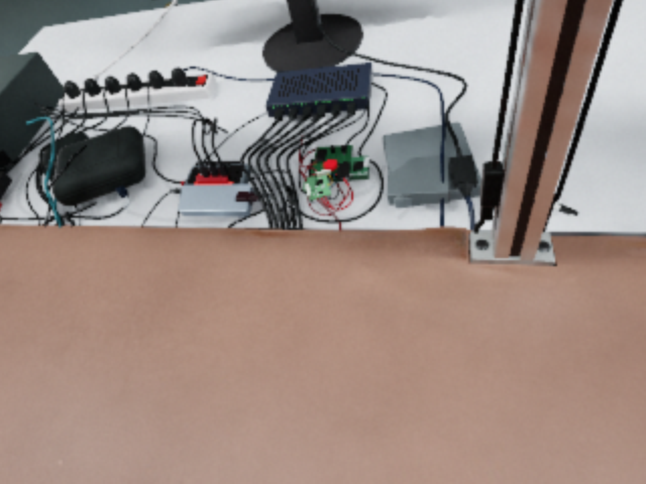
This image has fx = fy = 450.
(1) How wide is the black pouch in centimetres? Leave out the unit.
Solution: 14.7
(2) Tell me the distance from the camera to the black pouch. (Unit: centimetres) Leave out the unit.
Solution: 70.9
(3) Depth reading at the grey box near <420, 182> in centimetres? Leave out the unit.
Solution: 56.9
